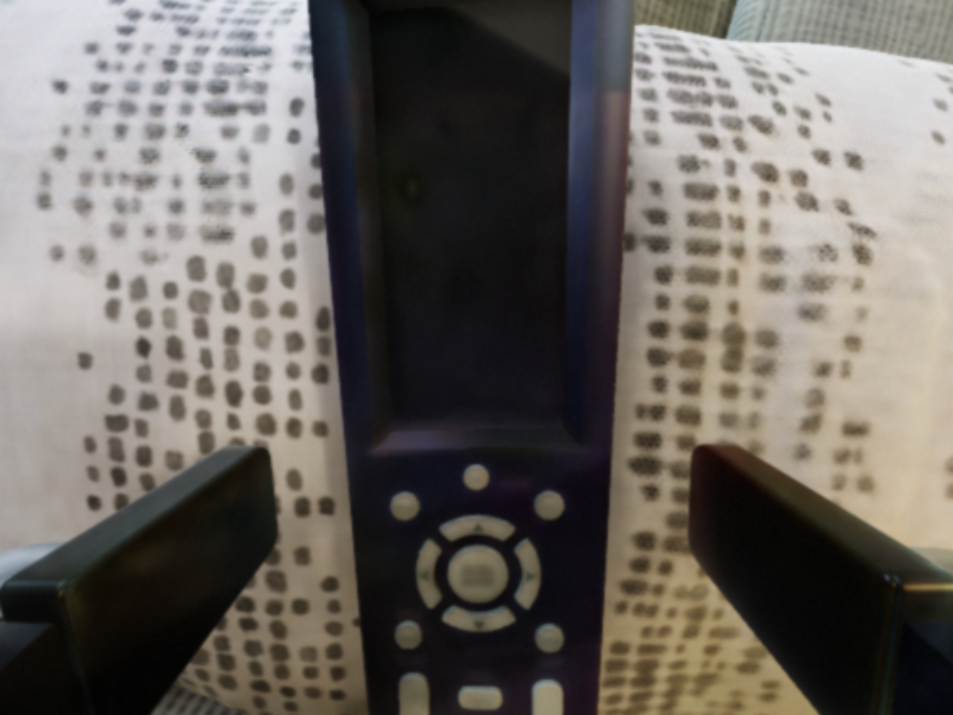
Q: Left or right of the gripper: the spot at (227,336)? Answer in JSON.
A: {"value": "left"}
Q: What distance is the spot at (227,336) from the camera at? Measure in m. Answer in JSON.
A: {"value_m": 0.103}
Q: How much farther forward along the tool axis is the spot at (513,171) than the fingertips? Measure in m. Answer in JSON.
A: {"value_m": 0.005}
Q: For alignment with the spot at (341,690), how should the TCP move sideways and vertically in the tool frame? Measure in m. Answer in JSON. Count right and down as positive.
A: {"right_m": -0.043, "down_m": 0.081}
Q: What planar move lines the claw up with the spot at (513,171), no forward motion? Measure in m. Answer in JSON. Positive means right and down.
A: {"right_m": 0.007, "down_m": -0.060}
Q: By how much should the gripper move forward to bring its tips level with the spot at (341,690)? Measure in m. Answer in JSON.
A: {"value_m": 0.018}
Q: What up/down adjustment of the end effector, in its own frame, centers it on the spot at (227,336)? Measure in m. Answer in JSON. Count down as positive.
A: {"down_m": -0.025}
